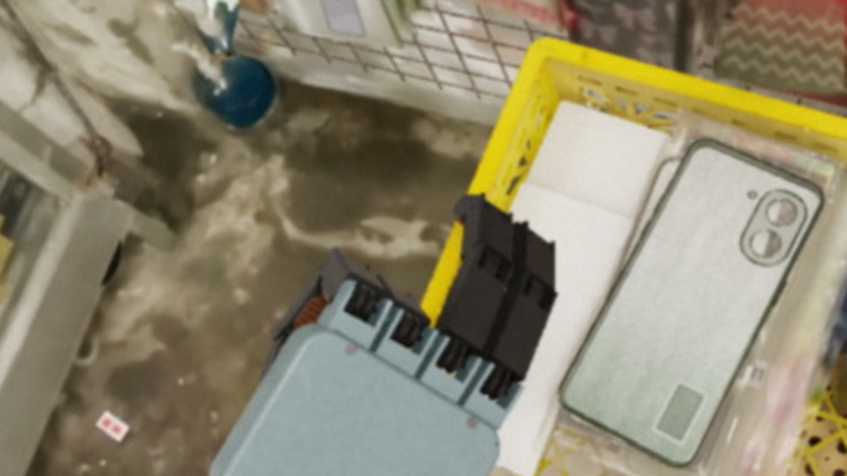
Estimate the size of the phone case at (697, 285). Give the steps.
Real span ≈ 17.4 cm
Endpoints: (618, 439), (763, 161)
Span in the image = √((763 − 618)² + (439 − 161)²) = 314 px
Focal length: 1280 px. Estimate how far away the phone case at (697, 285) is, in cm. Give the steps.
Distance = focal length × real span / span in the image = 1280 × 17.4 / 314 = 70.9 cm
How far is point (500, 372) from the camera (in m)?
0.59
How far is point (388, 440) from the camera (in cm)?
56.8
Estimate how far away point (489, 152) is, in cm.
75.5
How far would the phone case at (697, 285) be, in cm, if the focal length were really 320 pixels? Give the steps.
Distance = focal length × real span / span in the image = 320 × 17.4 / 314 = 17.7 cm
